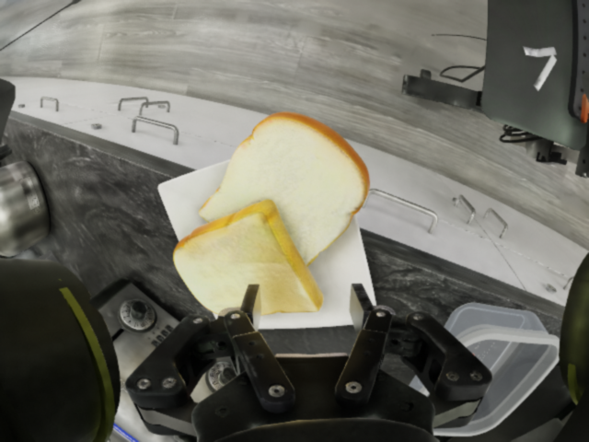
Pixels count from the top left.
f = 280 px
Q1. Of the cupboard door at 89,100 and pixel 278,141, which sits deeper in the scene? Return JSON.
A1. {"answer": "cupboard door at 89,100"}

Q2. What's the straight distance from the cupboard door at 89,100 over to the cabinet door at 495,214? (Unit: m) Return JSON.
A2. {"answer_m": 1.077}

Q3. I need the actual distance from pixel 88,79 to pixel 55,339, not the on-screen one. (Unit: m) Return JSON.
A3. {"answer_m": 1.939}

